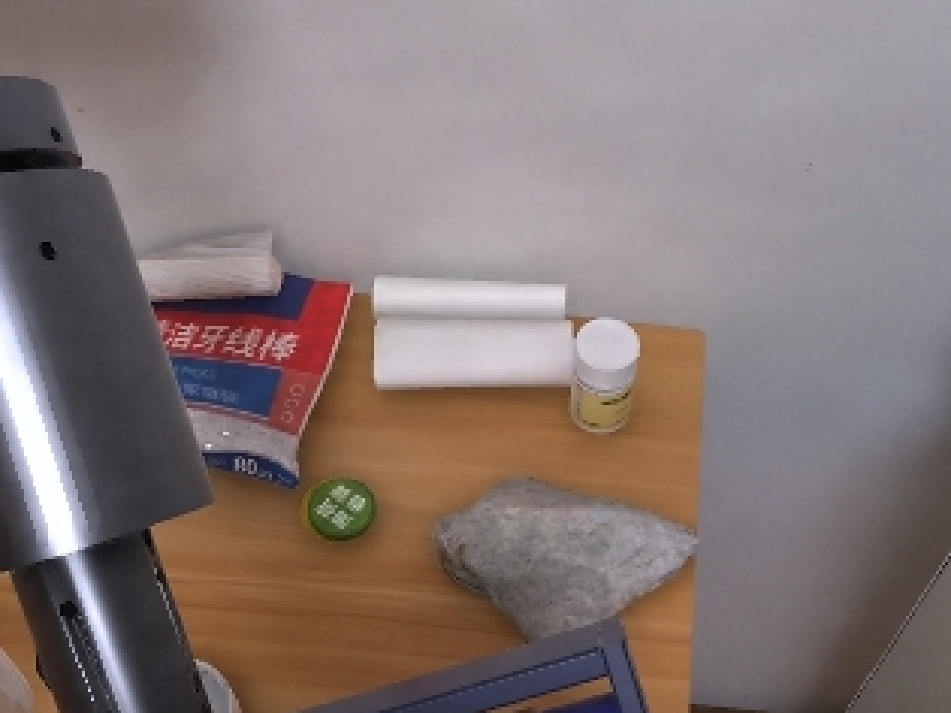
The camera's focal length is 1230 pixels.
As far as I can tell, the grey cloth is 69.1 cm from the camera.
The green round lid has a width of 4.0 cm.
